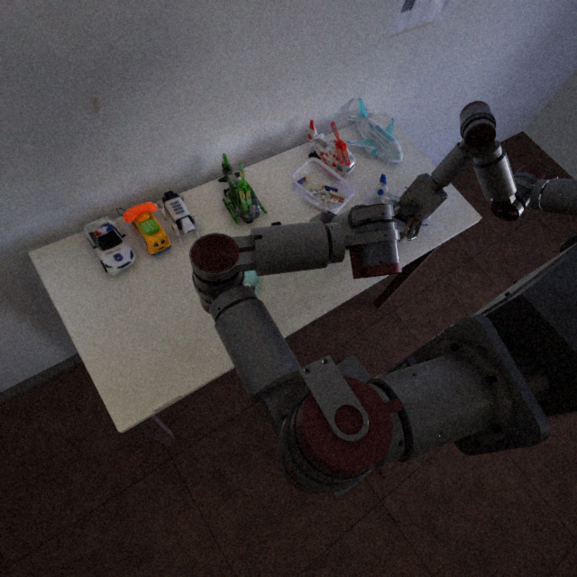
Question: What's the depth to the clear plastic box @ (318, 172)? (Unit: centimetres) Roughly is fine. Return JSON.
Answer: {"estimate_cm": 123}

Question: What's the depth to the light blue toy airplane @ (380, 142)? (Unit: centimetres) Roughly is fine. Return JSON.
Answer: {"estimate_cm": 128}

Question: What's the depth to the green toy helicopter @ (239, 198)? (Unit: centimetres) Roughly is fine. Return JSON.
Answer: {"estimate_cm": 106}

